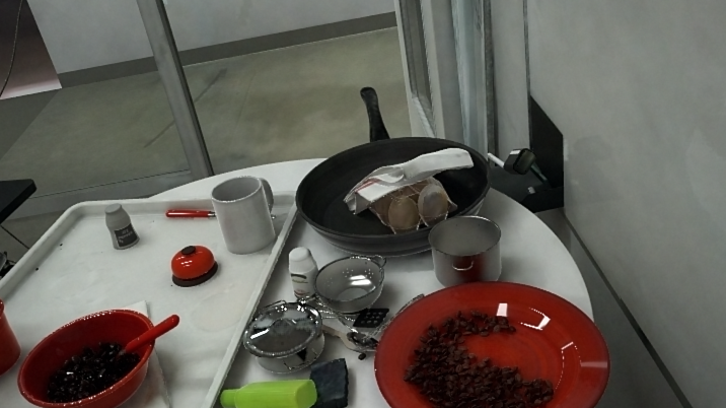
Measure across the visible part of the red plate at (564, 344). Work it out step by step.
True size ≈ 25.7 cm
Opposite edges: (374, 364), (610, 364)
Apparent size = 610 − 374 = 236 px
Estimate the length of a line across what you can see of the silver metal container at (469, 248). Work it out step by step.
True size ≈ 8.8 cm
Opposite edges: (432, 254), (499, 245)
Apparent size = √((499 − 432)² + (254 − 245)²) = 68 px
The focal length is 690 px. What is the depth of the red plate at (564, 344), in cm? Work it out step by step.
Distance from the camera = focal length × true size ÷ apparent size = 690 × 25.7 ÷ 236 = 75.1 cm
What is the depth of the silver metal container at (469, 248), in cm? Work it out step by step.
Distance from the camera = focal length × true size ÷ apparent size = 690 × 8.8 ÷ 68 = 89.3 cm
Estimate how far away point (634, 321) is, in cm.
104.9
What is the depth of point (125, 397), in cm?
81.6
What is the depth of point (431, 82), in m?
1.95
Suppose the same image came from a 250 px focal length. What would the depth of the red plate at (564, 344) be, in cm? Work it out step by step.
Distance from the camera = focal length × true size ÷ apparent size = 250 × 25.7 ÷ 236 = 27.2 cm
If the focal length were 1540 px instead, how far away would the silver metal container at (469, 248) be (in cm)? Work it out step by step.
Distance from the camera = focal length × true size ÷ apparent size = 1540 × 8.8 ÷ 68 = 199.3 cm
